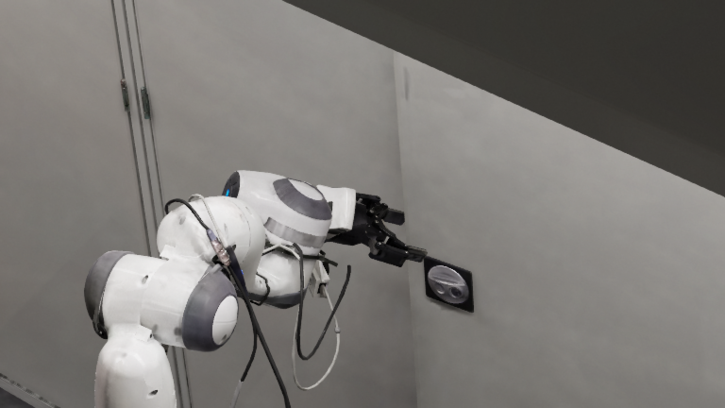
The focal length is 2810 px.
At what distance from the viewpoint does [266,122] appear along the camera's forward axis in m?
4.619

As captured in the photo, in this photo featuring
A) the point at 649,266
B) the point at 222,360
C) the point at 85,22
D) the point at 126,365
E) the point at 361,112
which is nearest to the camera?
the point at 126,365

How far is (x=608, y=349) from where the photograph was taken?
430.0 cm

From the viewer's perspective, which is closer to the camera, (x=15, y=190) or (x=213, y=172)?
(x=213, y=172)

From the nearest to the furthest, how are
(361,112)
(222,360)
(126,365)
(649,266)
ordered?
(126,365), (649,266), (361,112), (222,360)

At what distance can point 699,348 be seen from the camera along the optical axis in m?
4.185

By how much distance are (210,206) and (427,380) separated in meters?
0.854

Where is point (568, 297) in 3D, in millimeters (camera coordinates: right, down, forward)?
(314, 142, 4277)

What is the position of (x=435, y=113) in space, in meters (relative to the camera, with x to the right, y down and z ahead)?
(0.109, -0.135, 4.193)

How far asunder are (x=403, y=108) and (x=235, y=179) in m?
0.279

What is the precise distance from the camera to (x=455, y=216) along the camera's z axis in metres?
4.308

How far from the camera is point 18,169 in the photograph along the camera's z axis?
5217 millimetres

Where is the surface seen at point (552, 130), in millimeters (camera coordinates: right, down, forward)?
(276, -106, 4079)

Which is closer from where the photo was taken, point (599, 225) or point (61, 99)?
point (599, 225)

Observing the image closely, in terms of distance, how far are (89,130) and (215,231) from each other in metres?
1.213

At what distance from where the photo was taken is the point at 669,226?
4.066 m

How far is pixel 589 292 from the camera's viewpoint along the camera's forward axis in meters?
4.245

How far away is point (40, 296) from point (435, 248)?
4.218 ft

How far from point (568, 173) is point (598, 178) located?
0.162 feet

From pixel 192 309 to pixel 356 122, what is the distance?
0.804 meters

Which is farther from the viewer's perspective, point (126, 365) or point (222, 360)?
point (222, 360)

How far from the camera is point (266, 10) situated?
4.450 m

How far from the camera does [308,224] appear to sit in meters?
4.098
